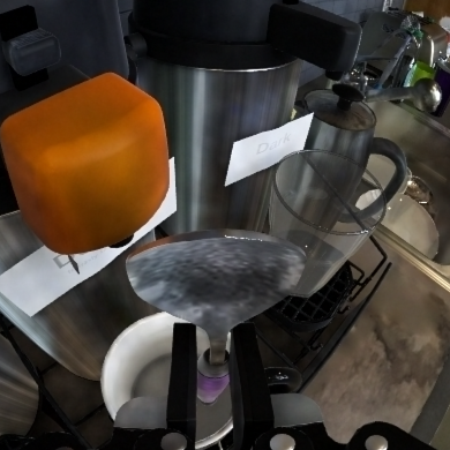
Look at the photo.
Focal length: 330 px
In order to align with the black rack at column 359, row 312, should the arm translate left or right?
right

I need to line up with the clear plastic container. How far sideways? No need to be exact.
right: 5 in

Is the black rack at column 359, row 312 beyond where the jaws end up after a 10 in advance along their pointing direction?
no

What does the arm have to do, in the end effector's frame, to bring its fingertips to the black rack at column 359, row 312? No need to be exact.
right: 6 in, down: 5 in, forward: 6 in

